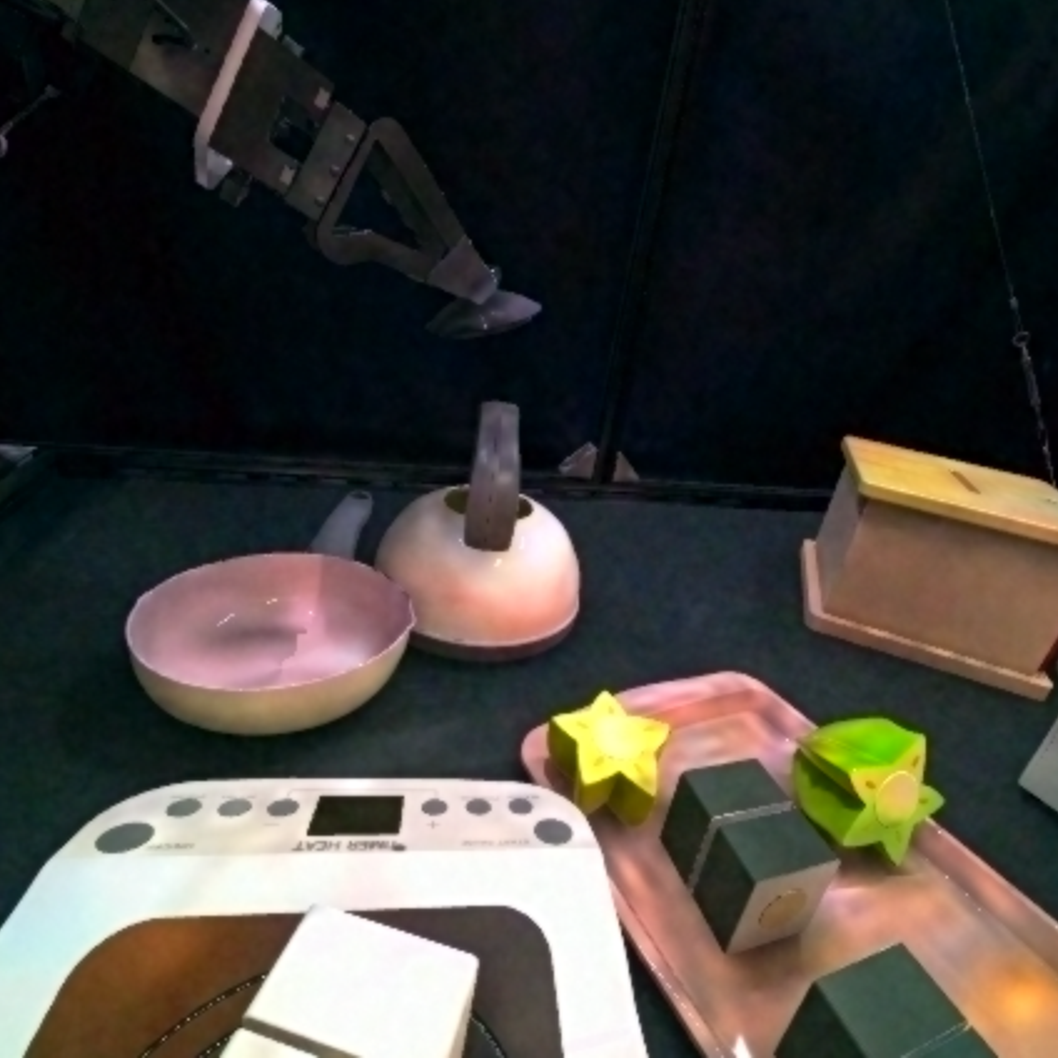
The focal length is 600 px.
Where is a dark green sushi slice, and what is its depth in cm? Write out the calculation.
Pixel: (787, 884)
Edge pixels: (693, 900), (835, 853)
Size in pixels = sqrt((835 - 693)**2 + (900 - 853)**2) = 150 px
True size ~ 5.2 cm
Depth = focal length * true size / size in pixels = 600 * 5.2 / 150 = 20.8 cm
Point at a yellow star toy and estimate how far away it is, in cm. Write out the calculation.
Pixel: (627, 754)
Edge pixels: (546, 740), (658, 769)
Size in pixels = sqrt((658 - 546)**2 + (769 - 740)**2) = 116 px
True size ~ 4.6 cm
Depth = focal length * true size / size in pixels = 600 * 4.6 / 116 = 23.8 cm
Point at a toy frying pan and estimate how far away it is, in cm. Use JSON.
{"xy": [323, 605], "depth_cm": 32.9}
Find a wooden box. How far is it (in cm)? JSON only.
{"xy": [879, 545], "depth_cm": 38.6}
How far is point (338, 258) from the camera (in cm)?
22.9
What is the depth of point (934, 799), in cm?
23.7
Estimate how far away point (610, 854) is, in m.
0.224
